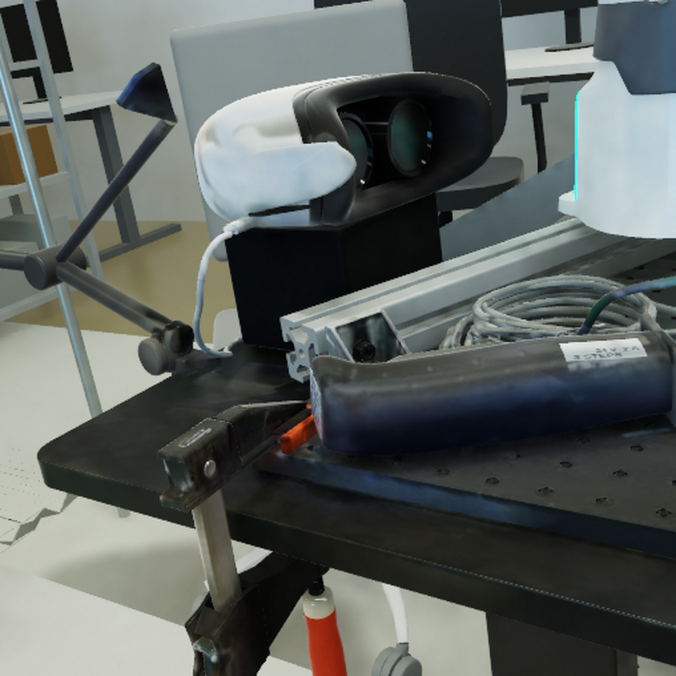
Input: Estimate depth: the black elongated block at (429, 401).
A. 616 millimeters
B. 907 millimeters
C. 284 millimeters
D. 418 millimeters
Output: D. 418 millimeters
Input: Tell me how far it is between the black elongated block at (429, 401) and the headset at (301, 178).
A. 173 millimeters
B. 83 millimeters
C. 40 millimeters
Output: A. 173 millimeters
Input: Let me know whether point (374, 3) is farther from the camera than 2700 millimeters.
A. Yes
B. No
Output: B. No
